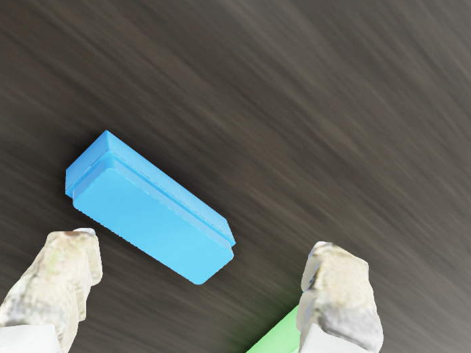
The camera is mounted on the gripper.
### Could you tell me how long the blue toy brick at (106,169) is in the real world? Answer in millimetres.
58mm

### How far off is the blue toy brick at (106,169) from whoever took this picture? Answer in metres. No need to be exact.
0.14m

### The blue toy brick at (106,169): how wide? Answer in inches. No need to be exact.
1in

